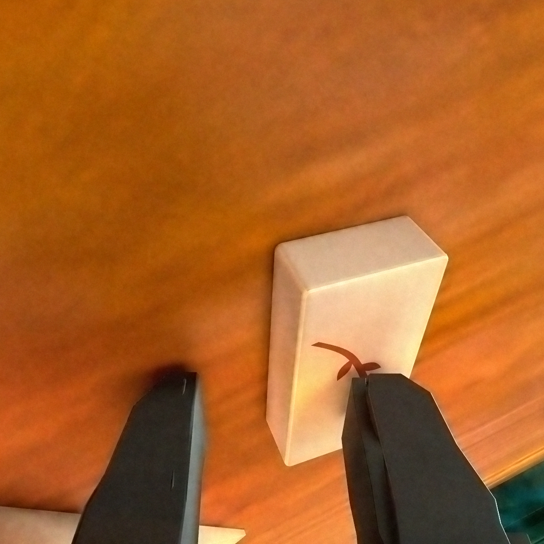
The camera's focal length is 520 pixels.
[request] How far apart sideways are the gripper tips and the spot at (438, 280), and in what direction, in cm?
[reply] I'd say 3.1 centimetres right.
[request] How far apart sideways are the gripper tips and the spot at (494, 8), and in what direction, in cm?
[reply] I'd say 3.5 centimetres right.
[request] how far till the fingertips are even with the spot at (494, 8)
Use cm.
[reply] Roughly 2.4 centimetres ahead of the tips.
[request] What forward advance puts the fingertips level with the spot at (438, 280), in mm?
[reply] 7 millimetres.
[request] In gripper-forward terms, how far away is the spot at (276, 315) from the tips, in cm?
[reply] Estimated 0.7 centimetres.
